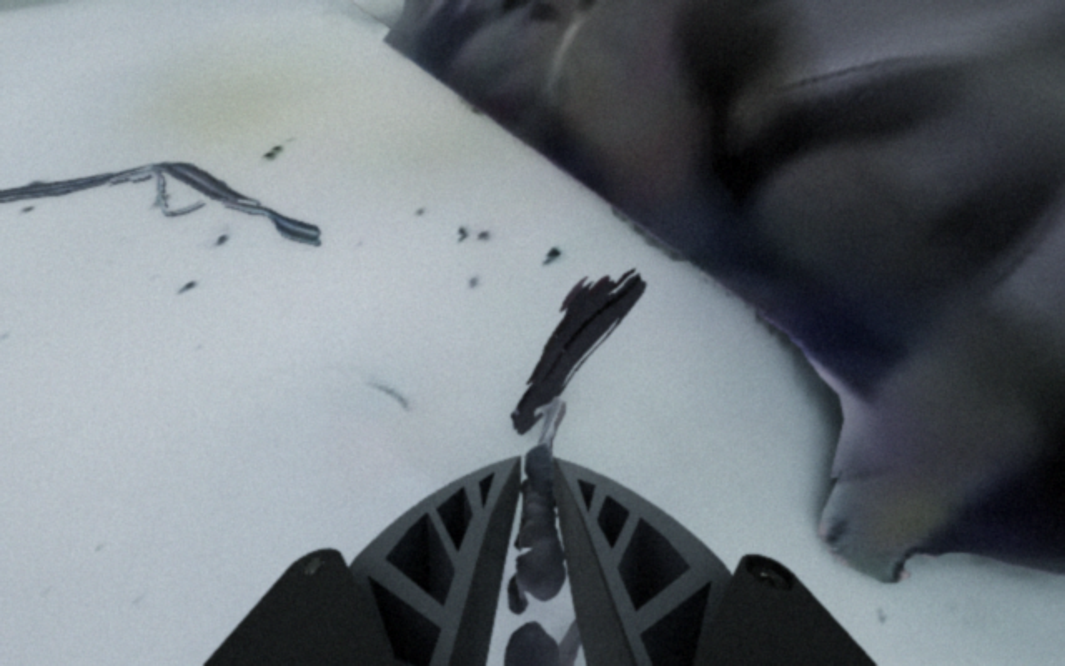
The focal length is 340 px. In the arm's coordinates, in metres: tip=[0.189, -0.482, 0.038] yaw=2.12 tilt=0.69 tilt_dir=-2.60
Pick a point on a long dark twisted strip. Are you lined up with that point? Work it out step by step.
Long dark twisted strip: at (283, 228)
Spot straight below the gripper: (533, 502)
Offset right in the image ≈ -0.183 m
Offset up in the image ≈ 0.176 m
Image right, in the arm's axes = (cos(yaw), sin(yaw)) = (cos(2.12), sin(2.12)) = (-0.522, 0.853)
Image up, in the arm's axes = (-sin(yaw), cos(yaw)) = (-0.853, -0.522)
Move = offset right × image right + offset up × image up = -0.183 × (-0.522, 0.853) + 0.176 × (-0.853, -0.522) = (-0.055, -0.248) m
New position = tip + move = (0.189, -0.482) + (-0.055, -0.248) = (0.134, -0.730) m
Distance to move = √((-0.055)² + (-0.248)²) = 0.254 m
Lined up (within 0.02 m)? 0.254 ≥ 0.02, so no
